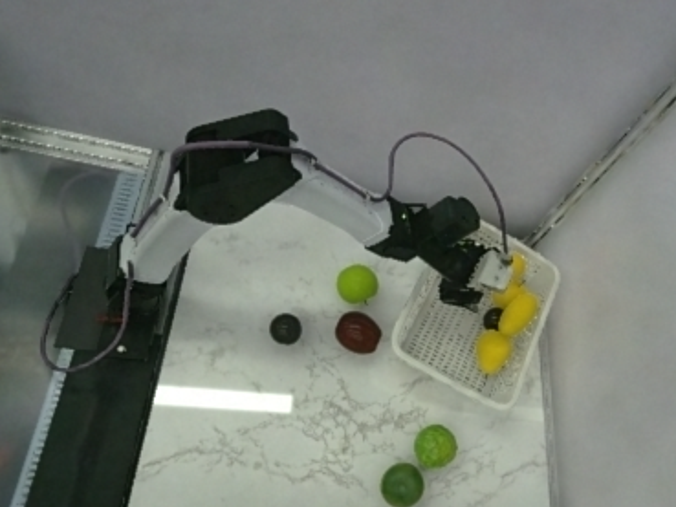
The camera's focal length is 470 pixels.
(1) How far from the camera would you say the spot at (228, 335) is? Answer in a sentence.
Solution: It's roughly 34.4 inches from the lens.
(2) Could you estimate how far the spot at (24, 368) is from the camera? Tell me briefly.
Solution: Around 32.2 inches.
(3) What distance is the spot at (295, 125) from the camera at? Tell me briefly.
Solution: 36.5 inches.
